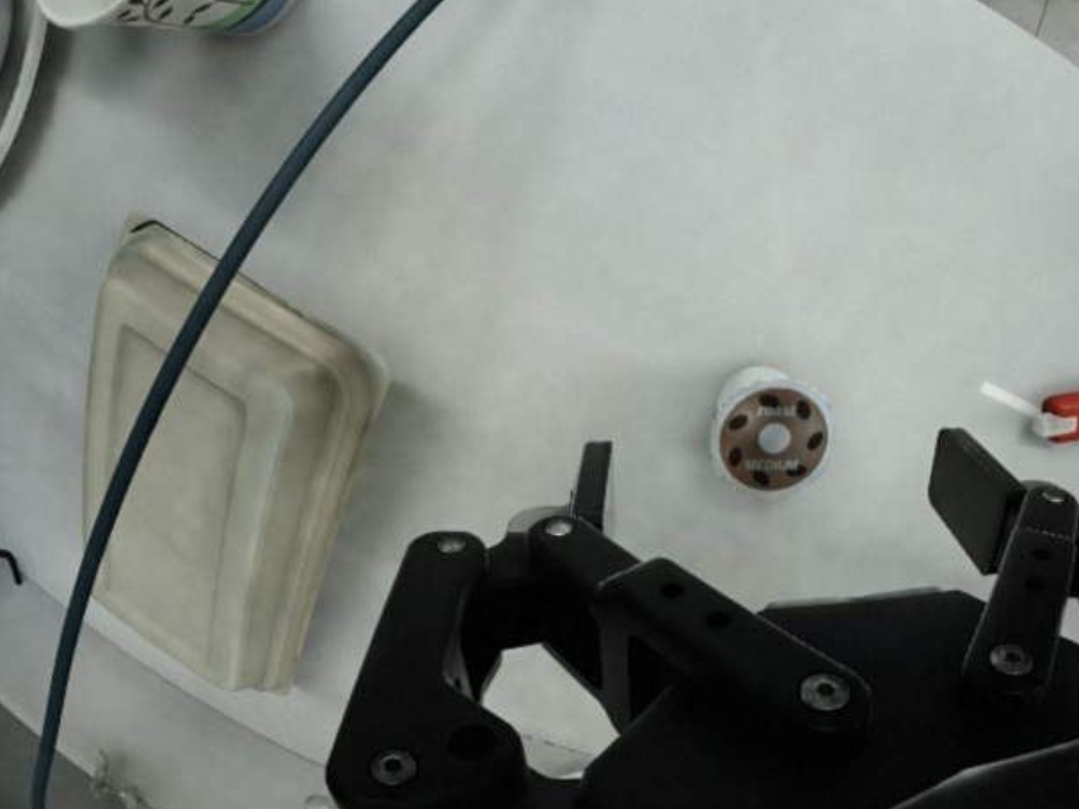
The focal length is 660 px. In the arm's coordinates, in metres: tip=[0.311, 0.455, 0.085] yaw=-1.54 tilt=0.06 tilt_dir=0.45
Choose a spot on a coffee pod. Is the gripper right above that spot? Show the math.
Coffee pod: pixel (777, 434)
Spot straight below the gripper: (722, 342)
Offset right in the picture ≈ 0.018 m
Offset up in the picture ≈ -0.027 m
Picture right, in the arm's axes = (cos(yaw), sin(yaw)) = (cos(-1.54), sin(-1.54)) = (0.031, -1.000)
Picture up, in the arm's axes = (-sin(yaw), cos(yaw)) = (1.000, 0.031)
Move = offset right × picture right + offset up × picture up = 0.018 × (0.031, -1.000) + (-0.027) × (1.000, 0.031) = (-0.026, -0.019) m
Target = tip + move = (0.311, 0.455) + (-0.026, -0.019) = (0.285, 0.436) m
Length of the move = √((-0.026)² + (-0.019)²) = 0.032 m
Lined up (within 0.02 m)? 0.032 ≥ 0.02, so no
